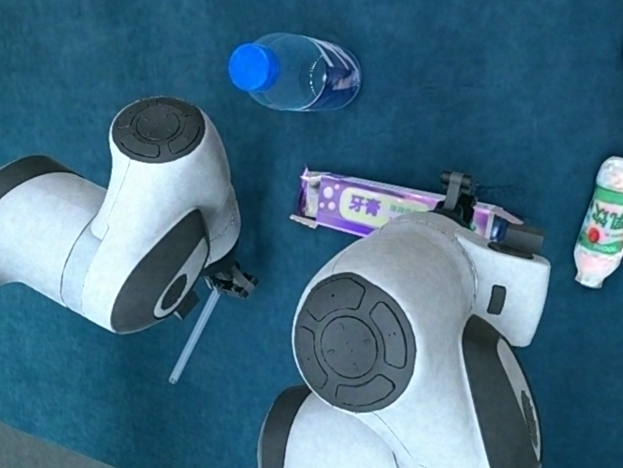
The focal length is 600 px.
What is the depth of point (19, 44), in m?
0.871
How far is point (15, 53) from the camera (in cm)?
87.6
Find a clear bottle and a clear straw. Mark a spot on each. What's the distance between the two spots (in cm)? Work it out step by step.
Clear bottle: pixel (323, 69), depth ≈ 54.1 cm
Clear straw: pixel (212, 296), depth ≈ 75.1 cm
Gap across the image ≈ 27.3 cm
Depth gap = 75.1 - 54.1 = 21.0 cm
Total distance = √(gap across the image² + depth gap²) = √(27.3² + 21.0²) = 34.4 cm
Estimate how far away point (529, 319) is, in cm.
41.2
